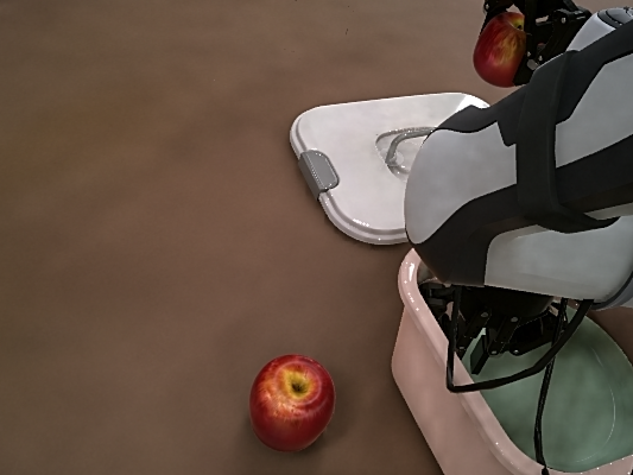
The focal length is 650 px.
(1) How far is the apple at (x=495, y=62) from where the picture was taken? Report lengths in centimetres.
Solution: The scene depth at the apple at (x=495, y=62) is 67.5 cm.
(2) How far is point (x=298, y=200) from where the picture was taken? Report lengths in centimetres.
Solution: The scene depth at point (x=298, y=200) is 79.2 cm.
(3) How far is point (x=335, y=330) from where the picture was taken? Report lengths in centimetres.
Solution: The scene depth at point (x=335, y=330) is 67.6 cm.
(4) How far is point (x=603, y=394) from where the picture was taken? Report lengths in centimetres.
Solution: The scene depth at point (x=603, y=394) is 67.6 cm.
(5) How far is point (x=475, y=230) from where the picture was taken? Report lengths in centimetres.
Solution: The scene depth at point (x=475, y=230) is 30.6 cm.
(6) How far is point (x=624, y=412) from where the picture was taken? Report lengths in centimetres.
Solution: The scene depth at point (x=624, y=412) is 66.0 cm.
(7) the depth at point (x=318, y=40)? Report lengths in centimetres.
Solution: The estimated depth of point (x=318, y=40) from the camera is 103.5 cm.
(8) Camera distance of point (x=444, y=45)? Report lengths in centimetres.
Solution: Measured from the camera, point (x=444, y=45) is 110.5 cm away.
